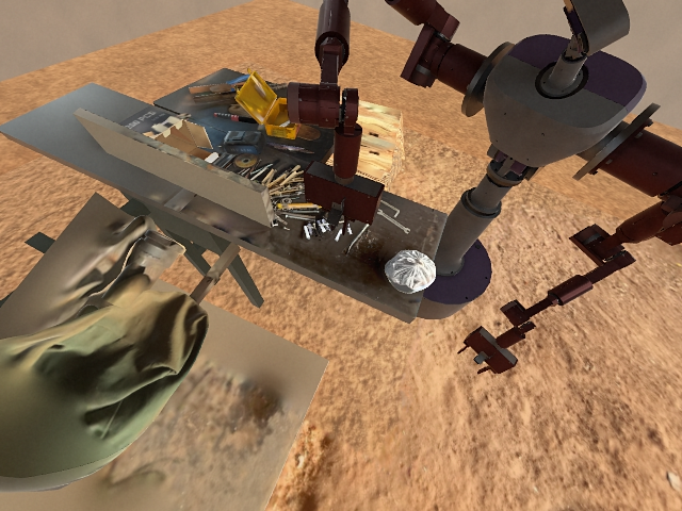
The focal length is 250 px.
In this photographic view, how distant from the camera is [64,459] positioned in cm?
43.2

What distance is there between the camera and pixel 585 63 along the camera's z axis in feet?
1.709

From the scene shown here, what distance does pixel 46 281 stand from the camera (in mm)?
678

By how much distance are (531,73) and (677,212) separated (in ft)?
1.321

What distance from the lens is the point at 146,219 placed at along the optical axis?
73.0 centimetres

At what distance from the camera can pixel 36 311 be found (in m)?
0.641

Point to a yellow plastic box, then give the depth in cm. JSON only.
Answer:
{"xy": [265, 98], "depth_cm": 88.7}

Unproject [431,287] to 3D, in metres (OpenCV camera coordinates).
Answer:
(0.454, 0.164, 1.268)

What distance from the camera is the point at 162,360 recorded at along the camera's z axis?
21.62 inches

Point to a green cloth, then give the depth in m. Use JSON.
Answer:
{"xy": [85, 379], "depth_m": 0.489}

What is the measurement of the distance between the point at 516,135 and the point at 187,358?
0.957 m

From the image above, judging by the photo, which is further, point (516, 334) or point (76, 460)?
point (516, 334)

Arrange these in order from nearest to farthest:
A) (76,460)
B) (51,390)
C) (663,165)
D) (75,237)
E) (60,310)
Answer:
1. (76,460)
2. (51,390)
3. (663,165)
4. (60,310)
5. (75,237)

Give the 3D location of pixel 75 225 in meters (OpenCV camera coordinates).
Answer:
(-0.811, -0.093, 0.767)

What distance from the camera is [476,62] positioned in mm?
662

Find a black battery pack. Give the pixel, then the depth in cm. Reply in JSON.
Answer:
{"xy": [243, 143], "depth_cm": 78.7}

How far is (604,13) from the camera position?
0.363 meters

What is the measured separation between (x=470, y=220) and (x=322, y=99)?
86.1 centimetres

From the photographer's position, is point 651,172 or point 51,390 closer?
point 51,390

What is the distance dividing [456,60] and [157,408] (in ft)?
3.593
